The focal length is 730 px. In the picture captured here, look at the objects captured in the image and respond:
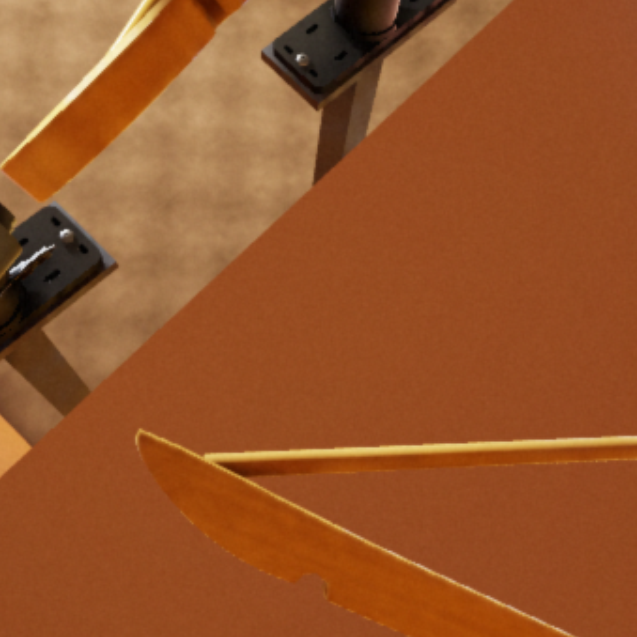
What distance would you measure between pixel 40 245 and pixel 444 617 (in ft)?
1.75

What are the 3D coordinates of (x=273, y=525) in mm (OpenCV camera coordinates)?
(-14, 67, 230)

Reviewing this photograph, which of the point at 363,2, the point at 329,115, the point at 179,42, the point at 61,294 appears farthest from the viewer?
the point at 329,115

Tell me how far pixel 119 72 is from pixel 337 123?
0.72m

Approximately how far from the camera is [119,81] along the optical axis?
8.31 inches

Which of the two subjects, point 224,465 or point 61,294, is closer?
point 224,465

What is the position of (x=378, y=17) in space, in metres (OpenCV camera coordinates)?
(0.060, -0.285, 0.738)

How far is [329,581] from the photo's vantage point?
0.23 m

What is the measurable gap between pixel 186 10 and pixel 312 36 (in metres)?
0.57

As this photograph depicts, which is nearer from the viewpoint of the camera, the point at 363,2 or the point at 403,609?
the point at 403,609

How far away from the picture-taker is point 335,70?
745mm

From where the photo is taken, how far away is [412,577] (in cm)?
22.4

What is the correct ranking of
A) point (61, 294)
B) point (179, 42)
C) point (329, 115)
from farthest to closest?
point (329, 115)
point (61, 294)
point (179, 42)

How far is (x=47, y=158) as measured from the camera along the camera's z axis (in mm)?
213

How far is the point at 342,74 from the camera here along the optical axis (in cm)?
74.8

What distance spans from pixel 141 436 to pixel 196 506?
0.03 metres

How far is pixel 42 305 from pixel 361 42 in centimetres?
40.2

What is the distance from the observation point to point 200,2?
226 mm

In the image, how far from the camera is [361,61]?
759 millimetres

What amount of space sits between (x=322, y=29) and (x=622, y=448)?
615 mm

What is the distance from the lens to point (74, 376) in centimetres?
81.5

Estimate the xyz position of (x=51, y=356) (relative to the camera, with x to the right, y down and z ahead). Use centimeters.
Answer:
(-26.4, 4.1, 74.1)

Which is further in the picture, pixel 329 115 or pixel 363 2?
pixel 329 115
